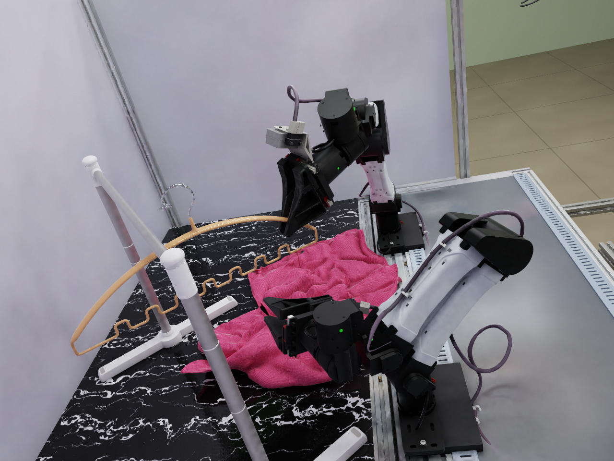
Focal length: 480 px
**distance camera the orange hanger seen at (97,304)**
That's 0.667 m.

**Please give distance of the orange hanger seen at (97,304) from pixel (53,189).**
It comes to 0.649 m.

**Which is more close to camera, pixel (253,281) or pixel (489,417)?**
Pixel (489,417) is closer to the camera.

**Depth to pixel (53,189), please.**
1.182 m.

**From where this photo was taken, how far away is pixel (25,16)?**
That's 1.177 m.

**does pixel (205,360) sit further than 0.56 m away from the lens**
Yep

